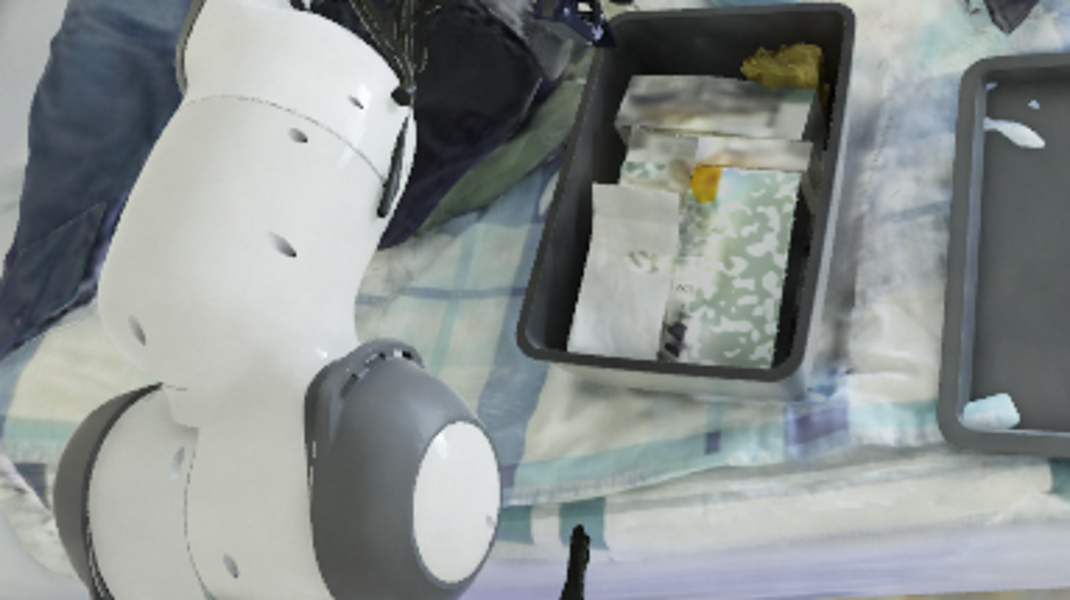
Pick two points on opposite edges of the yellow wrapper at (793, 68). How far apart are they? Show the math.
True size ~ 7.8 cm
Opposite edges: (760, 50), (829, 88)
Size in pixels = sqrt((829 - 760)**2 + (88 - 50)**2) = 79 px
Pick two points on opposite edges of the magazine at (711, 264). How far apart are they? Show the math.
True size ~ 14.0 cm
Opposite edges: (628, 252), (784, 275)
Size in pixels = sqrt((784 - 628)**2 + (275 - 252)**2) = 158 px
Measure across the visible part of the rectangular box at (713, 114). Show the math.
True size ~ 19.0 cm
Opposite edges: (620, 108), (823, 122)
Size in pixels = sqrt((823 - 620)**2 + (122 - 108)**2) = 203 px
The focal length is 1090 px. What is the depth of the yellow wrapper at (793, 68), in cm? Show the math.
Distance = focal length * true size / size in pixels = 1090 * 7.8 / 79 = 107.6 cm
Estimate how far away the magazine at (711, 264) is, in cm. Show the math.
Distance = focal length * true size / size in pixels = 1090 * 14.0 / 158 = 96.6 cm
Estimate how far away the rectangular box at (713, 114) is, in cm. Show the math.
Distance = focal length * true size / size in pixels = 1090 * 19.0 / 203 = 102.0 cm
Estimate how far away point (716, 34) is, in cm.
104.8
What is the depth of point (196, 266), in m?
0.441
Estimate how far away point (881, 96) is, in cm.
103.0
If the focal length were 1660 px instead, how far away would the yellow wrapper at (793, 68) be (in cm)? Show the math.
Distance = focal length * true size / size in pixels = 1660 * 7.8 / 79 = 163.9 cm
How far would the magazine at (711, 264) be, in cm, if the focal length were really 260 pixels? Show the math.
Distance = focal length * true size / size in pixels = 260 * 14.0 / 158 = 23.0 cm
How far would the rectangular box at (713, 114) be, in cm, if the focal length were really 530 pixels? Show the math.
Distance = focal length * true size / size in pixels = 530 * 19.0 / 203 = 49.6 cm
